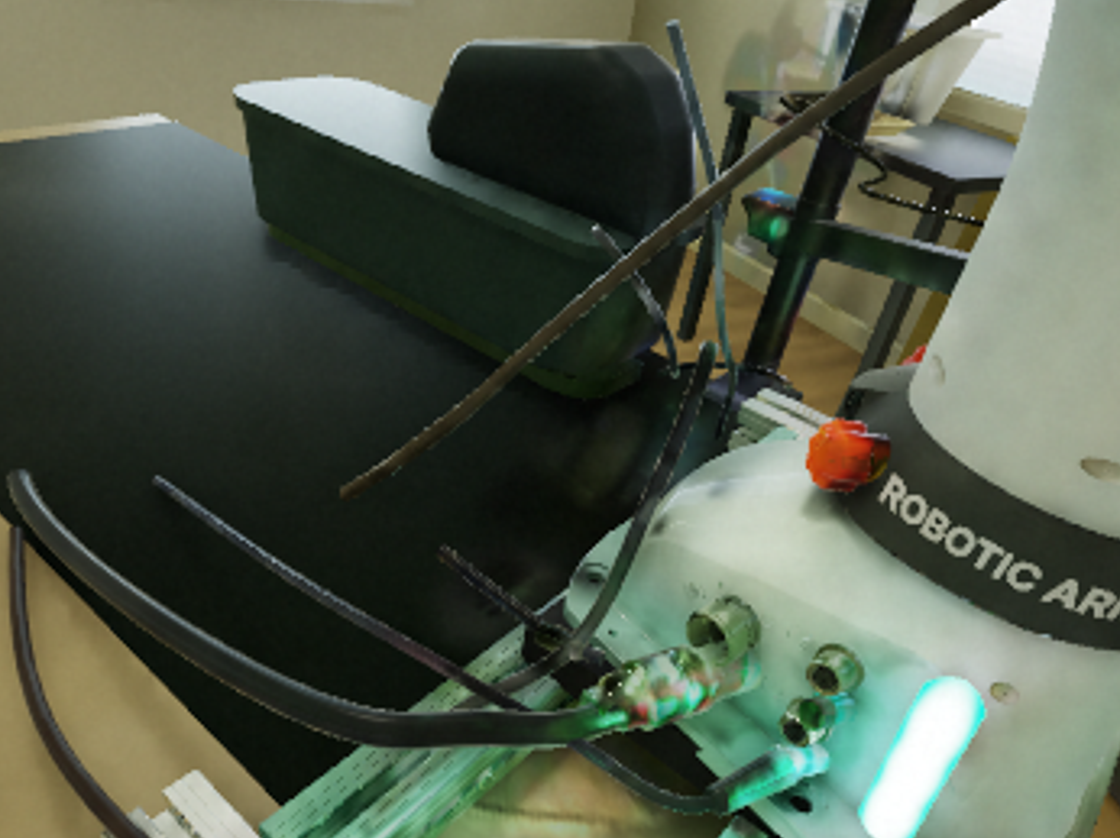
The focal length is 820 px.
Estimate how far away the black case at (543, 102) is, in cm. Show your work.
Actual size ≈ 18.6 cm
Edges: (450, 65), (695, 163)
Size in pixels = sqrt((695 - 450)^2 + (163 - 65)^2) = 264 px
Depth = focal length * actual size / size in pixels = 820 * 18.6 / 264 = 57.8 cm
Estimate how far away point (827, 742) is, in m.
0.302
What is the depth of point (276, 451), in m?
0.530
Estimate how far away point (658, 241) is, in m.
0.320
